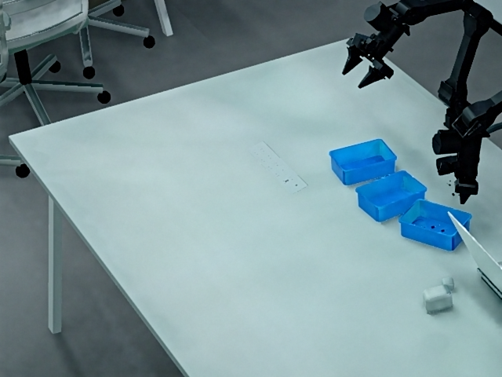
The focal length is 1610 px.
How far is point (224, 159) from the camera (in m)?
4.795
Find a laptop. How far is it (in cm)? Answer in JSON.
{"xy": [492, 276], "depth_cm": 406.7}
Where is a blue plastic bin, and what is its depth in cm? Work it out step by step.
Position in the image: (377, 153)
Opposite edges: (331, 169), (394, 154)
Size in pixels = √((394 − 331)² + (169 − 154)²) = 65 px
Actual size ≈ 18.6 cm
Distance from the camera = focal length × actual size / size in pixels = 1610 × 18.6 / 65 = 460.7 cm
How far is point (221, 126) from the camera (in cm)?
495.0
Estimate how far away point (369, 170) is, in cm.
462.8
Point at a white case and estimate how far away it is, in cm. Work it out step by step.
Position in the image: (442, 292)
Opposite edges: (422, 302), (451, 294)
Size in pixels = √((451 − 422)² + (302 − 294)²) = 30 px
Actual size ≈ 7.6 cm
Distance from the camera = focal length × actual size / size in pixels = 1610 × 7.6 / 30 = 407.9 cm
